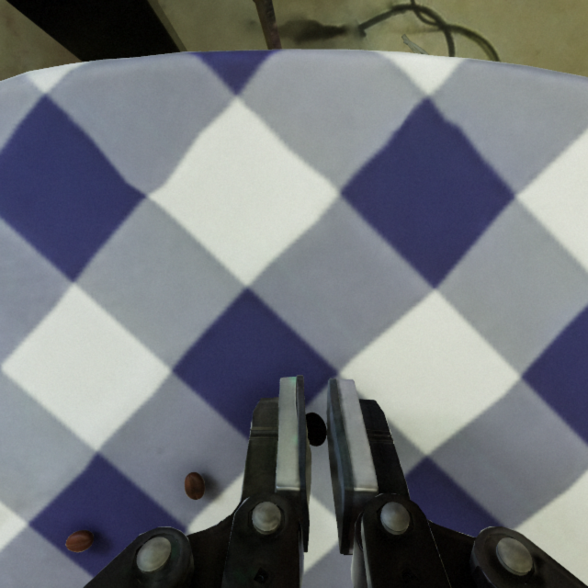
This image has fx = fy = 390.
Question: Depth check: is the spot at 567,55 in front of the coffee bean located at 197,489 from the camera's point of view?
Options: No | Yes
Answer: No

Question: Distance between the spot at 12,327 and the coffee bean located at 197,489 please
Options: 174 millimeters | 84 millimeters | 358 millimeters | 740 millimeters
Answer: 84 millimeters

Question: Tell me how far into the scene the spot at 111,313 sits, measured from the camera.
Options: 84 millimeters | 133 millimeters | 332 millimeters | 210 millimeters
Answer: 133 millimeters

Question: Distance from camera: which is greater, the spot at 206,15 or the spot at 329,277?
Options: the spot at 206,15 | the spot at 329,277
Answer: the spot at 206,15

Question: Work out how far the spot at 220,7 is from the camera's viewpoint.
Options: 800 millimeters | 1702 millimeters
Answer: 800 millimeters

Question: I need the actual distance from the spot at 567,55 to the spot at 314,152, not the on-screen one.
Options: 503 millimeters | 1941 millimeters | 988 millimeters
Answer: 988 millimeters

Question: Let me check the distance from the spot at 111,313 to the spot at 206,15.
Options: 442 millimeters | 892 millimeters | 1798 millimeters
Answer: 892 millimeters

